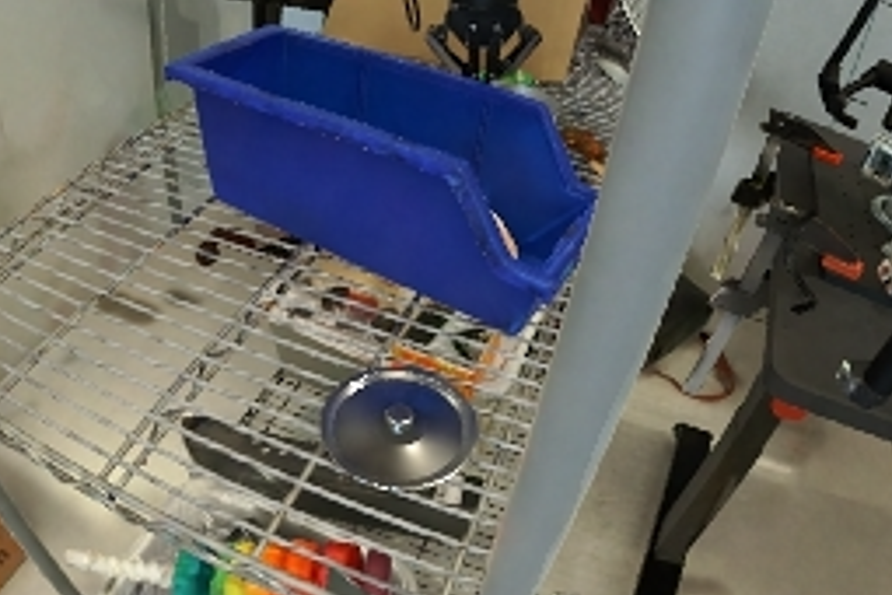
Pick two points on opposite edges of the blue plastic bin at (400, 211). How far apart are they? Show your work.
Actual size ≈ 17.1 cm
Opposite edges: (332, 252), (416, 63)
Apparent size = √((416 - 332)² + (252 - 63)²) = 207 px
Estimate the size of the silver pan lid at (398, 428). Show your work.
Actual size ≈ 10.0 cm
Opposite edges: (318, 428), (478, 428)
Apparent size = 478 - 318 = 160 px
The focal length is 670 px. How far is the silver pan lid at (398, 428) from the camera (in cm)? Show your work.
Distance = focal length · actual size / apparent size = 670 · 10.0 / 160 = 41.9 cm
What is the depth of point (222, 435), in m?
0.927
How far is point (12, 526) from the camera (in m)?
0.553
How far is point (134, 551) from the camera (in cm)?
74.2
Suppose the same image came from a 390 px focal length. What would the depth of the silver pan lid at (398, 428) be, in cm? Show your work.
Distance = focal length · actual size / apparent size = 390 · 10.0 / 160 = 24.4 cm
